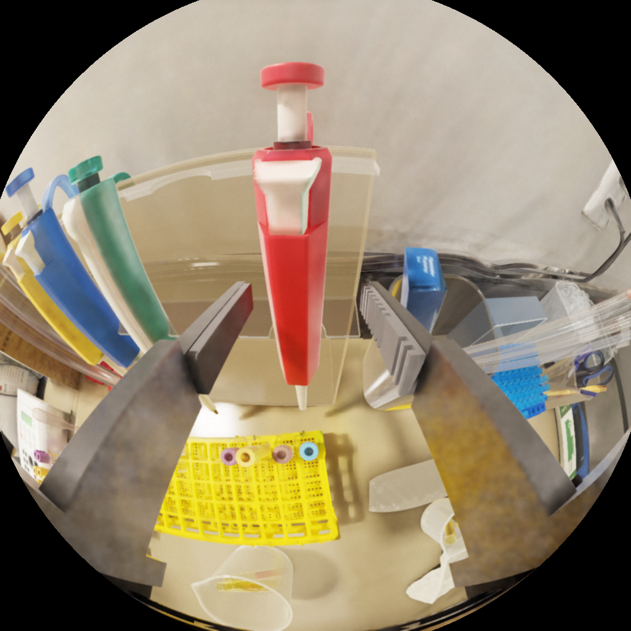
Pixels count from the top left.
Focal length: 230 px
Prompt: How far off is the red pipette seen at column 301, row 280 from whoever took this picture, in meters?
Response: 0.077 metres

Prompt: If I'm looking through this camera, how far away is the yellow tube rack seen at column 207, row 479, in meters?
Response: 0.181 metres

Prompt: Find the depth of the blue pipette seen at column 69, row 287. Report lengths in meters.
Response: 0.075 metres

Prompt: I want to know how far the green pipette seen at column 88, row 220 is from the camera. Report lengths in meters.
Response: 0.057 metres

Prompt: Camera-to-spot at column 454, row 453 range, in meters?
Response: 0.031 metres

